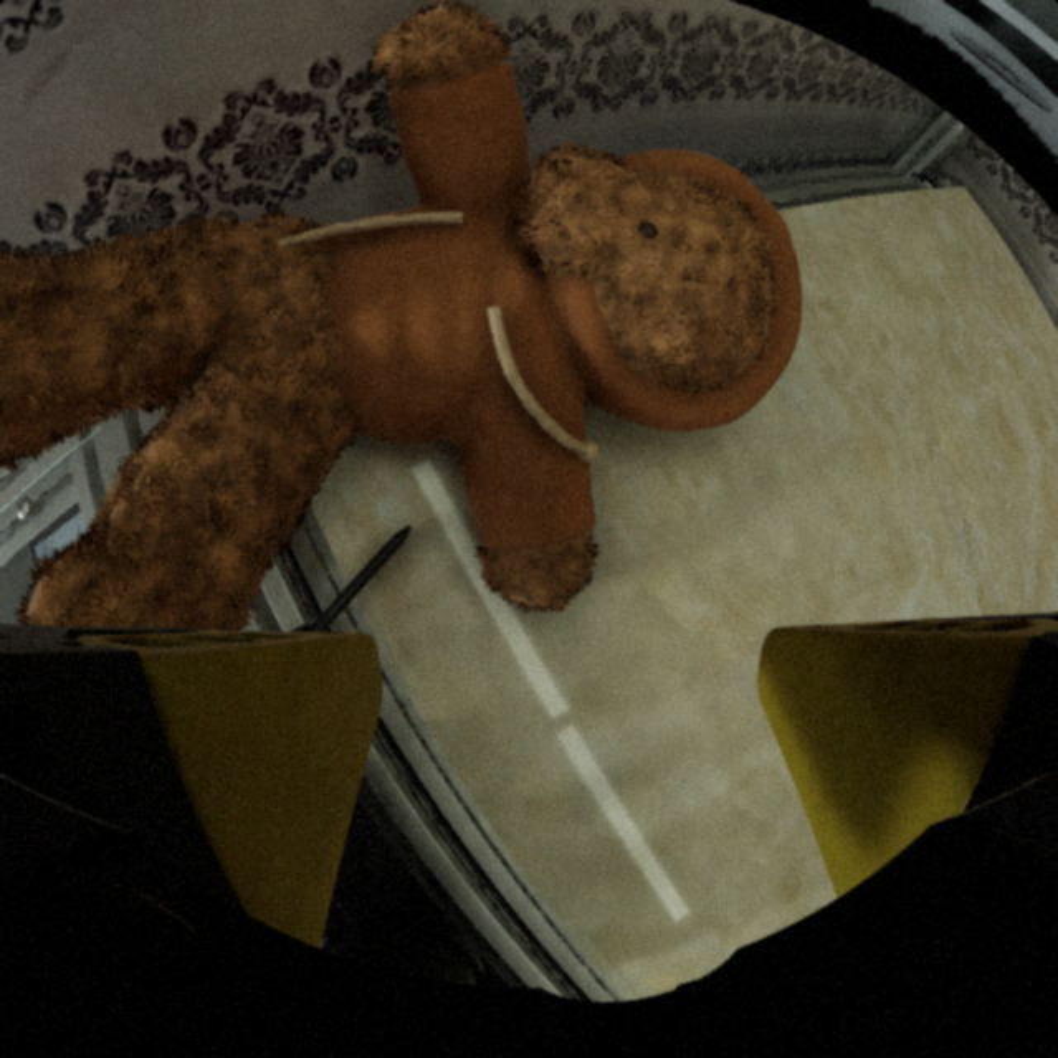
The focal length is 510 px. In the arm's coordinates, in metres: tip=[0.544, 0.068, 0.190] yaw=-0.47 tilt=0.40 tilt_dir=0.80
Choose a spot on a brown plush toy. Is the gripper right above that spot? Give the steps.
Brown plush toy: at (369, 349)
Going straight down, the gripper lands at: (515, 651)
Gap right in the image ≈ -0.052 m
Gap up in the image ≈ 0.093 m
Image right, in the arm's axes = (cos(yaw), sin(yaw)) = (cos(-0.47), sin(-0.47)) = (0.892, -0.453)
Image up, in the arm's axes = (-sin(yaw), cos(yaw)) = (0.453, 0.892)
Move = gap right * image right + gap up * image up = -0.052 * (0.892, -0.453) + 0.093 * (0.453, 0.892) = (-0.004, 0.107) m
New position = tip + move = (0.544, 0.068) + (-0.004, 0.107) = (0.540, 0.175) m
Distance to move = sqrt((-0.004)^2 + 0.107^2) = 0.107 m
Lined up (within 0.02 m)? 0.107 >= 0.02, so no
